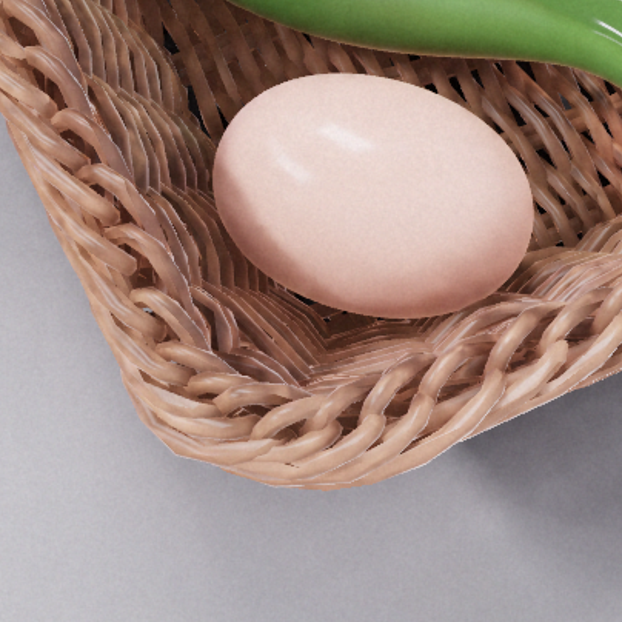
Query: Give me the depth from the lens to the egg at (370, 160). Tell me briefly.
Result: It's about 19.7 centimetres away.
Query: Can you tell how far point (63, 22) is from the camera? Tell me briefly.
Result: Roughly 20.8 centimetres from the viewpoint.
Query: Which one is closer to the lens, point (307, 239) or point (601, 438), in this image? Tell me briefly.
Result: Point (307, 239) is in front.
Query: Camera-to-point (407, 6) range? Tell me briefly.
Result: Somewhere near 22.7 centimetres.
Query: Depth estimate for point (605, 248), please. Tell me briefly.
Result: The depth is 22.5 centimetres.
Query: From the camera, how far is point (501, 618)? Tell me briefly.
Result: Point (501, 618) sits about 22.7 centimetres away.
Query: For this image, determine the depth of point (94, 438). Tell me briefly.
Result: Estimated at 23.7 centimetres.
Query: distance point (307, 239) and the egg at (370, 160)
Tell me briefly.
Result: About 1.7 centimetres, straight-line.
